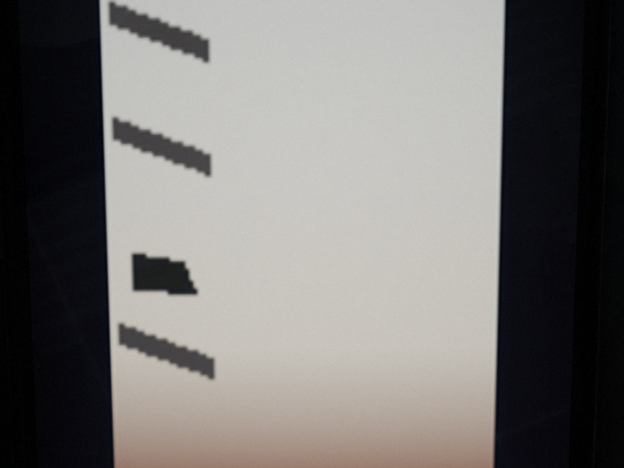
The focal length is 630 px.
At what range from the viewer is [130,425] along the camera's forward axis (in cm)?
8.2

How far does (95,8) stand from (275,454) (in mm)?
61

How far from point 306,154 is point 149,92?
2.1 cm

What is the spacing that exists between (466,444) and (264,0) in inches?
2.43

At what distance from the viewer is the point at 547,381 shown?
8.1cm

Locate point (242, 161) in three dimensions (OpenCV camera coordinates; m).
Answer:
(-0.009, -0.009, 0.079)

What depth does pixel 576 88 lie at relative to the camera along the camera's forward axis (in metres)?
0.078

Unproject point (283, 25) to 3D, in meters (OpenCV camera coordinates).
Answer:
(-0.003, -0.026, 0.077)

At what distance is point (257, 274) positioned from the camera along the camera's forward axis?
0.080 metres

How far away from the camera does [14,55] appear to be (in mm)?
78

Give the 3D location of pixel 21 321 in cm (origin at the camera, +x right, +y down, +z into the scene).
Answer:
(-3.7, 1.1, 8.1)

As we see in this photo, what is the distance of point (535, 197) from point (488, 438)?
0.032 meters

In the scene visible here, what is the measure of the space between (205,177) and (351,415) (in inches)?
1.41

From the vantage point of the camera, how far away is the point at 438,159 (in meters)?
0.079

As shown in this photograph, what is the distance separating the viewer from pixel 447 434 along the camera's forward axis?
8.2 centimetres

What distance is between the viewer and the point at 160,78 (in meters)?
0.078

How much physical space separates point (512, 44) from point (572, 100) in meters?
0.010

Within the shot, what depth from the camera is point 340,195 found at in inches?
3.12
